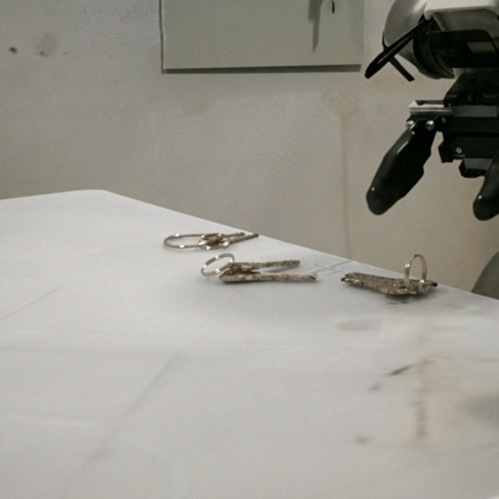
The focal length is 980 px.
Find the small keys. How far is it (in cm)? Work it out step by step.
Pixel: (213, 245)
Edge pixels: (163, 243), (241, 240)
Apparent size = sqrt((241 - 163)^2 + (243 - 240)^2) = 78 px
Real size: about 5.9 cm
Distance from the camera = focal length * real size / apparent size = 980 * 5.9 / 78 = 74.1 cm
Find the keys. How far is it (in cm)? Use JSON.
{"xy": [366, 279], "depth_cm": 57.4}
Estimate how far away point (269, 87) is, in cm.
128.1
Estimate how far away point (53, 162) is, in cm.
114.4
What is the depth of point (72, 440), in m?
0.359
